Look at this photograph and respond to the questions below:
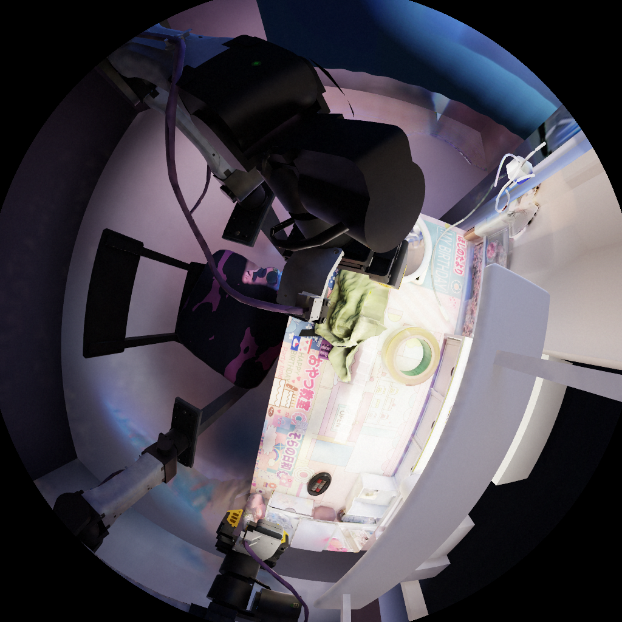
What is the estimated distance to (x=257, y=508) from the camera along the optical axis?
1.385 feet

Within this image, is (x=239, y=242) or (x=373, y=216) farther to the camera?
(x=239, y=242)

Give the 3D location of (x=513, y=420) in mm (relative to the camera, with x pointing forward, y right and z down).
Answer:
(111, 161, 87)

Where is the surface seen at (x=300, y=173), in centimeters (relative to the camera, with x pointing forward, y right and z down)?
(12.0, -0.6, -8.5)

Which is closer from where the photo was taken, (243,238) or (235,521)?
(235,521)

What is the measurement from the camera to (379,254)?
21.1 cm

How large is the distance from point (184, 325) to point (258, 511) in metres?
0.656

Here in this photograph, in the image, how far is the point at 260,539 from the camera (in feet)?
0.628

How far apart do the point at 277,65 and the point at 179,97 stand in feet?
0.223

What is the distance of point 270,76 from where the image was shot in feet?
0.250

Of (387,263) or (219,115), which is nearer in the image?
(219,115)

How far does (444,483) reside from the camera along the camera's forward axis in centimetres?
11.5

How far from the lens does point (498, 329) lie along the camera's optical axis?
11.5 cm

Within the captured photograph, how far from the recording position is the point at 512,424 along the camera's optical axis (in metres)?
0.111

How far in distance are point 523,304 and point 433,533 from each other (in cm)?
21.7

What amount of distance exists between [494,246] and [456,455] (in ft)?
1.291

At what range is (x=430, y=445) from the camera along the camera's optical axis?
345 millimetres
